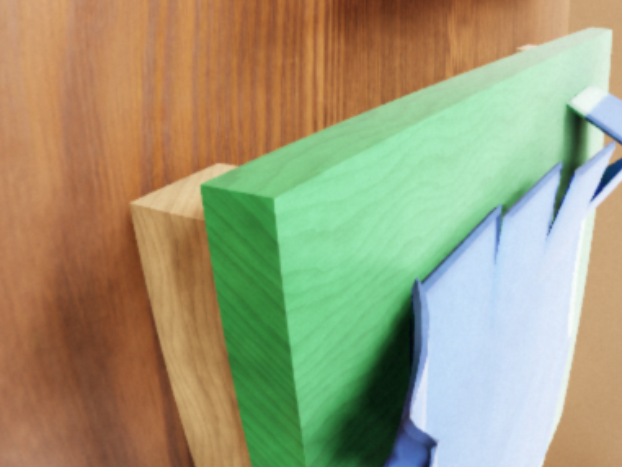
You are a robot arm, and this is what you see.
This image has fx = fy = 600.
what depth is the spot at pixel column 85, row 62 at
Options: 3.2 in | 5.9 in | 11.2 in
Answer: 5.9 in
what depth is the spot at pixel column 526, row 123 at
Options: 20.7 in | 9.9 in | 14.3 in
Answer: 9.9 in
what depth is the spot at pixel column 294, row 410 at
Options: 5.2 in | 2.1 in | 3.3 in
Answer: 5.2 in
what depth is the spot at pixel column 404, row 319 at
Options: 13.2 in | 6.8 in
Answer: 6.8 in
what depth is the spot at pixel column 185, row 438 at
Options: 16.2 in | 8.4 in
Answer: 8.4 in
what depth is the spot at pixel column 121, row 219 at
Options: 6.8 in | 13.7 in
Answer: 6.8 in
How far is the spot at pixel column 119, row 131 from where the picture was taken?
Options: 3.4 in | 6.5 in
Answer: 6.5 in
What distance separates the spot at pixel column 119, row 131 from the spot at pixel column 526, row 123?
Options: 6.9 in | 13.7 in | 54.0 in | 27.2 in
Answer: 6.9 in
